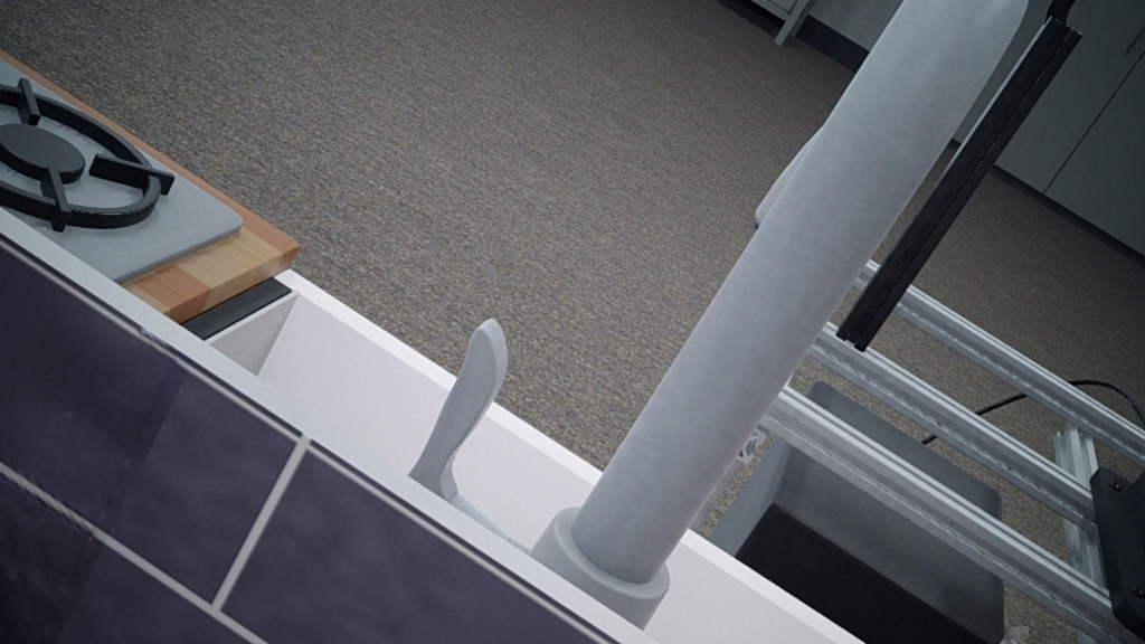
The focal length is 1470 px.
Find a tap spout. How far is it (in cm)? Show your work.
Pixel: (881, 132)
Endpoints: (750, 241), (840, 302)
Size in the image = √((840 - 750)² + (302 - 241)²) = 109 px
True size ≈ 2.5 cm
Distance from the camera = focal length · true size / size in the image = 1470 · 2.5 / 109 = 33.7 cm
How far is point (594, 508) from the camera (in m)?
0.366
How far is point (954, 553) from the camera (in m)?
0.928
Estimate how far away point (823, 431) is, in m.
0.748
